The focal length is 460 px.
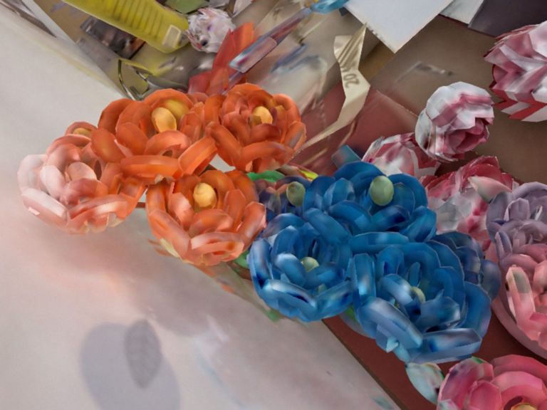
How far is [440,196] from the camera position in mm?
254

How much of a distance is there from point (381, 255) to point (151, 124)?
0.10m

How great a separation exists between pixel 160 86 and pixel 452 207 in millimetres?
342

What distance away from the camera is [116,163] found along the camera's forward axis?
157mm

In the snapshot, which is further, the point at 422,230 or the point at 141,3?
the point at 141,3

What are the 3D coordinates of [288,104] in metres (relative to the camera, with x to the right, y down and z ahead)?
(0.006, -0.040, 0.182)

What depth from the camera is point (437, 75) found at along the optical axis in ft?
1.04

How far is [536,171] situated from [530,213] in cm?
10.2

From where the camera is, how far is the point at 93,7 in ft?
1.47

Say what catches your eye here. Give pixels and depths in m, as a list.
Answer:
- orange flowers [178, 156]: 0.169 m
- paper flower [454, 108]: 0.232 m
- blue flowers [374, 269]: 0.154 m

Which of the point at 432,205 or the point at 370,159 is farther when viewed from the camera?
the point at 370,159

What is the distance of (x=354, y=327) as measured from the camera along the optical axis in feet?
0.78

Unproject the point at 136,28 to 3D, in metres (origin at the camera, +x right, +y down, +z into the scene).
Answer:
(-0.144, -0.185, 0.480)

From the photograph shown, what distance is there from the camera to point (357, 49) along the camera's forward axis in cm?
31.9

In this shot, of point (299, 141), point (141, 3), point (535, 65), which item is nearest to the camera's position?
point (299, 141)

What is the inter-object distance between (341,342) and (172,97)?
0.20m

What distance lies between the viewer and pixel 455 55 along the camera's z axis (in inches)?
12.34

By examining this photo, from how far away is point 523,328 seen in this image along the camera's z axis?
0.468 feet
